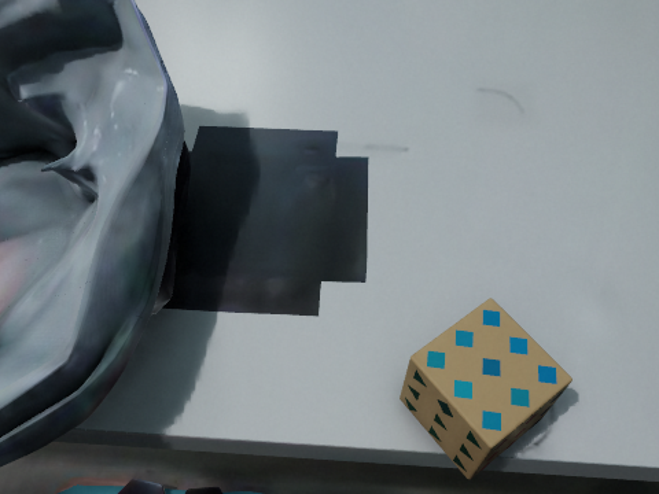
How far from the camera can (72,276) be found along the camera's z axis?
340 mm

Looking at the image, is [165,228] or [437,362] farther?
[165,228]

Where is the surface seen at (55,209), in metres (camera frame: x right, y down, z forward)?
(-0.181, -0.025, 0.445)

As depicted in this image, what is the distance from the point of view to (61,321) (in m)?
0.31

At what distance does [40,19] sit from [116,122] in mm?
66

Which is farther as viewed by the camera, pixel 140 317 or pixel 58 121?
pixel 58 121

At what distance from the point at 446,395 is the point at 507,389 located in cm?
3.0

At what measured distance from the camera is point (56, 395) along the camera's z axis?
29.5cm

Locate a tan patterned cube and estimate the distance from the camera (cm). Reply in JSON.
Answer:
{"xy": [483, 401], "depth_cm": 32.3}

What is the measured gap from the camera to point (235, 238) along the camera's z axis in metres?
0.44

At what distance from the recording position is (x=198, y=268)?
431 mm

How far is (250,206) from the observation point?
0.46m

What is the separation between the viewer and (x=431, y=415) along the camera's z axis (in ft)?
1.16

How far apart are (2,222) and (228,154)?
156mm

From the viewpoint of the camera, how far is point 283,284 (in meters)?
0.42

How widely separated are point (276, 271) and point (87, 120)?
0.482 ft

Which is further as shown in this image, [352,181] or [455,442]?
[352,181]

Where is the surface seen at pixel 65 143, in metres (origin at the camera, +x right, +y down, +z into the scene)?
(-0.181, -0.071, 0.461)
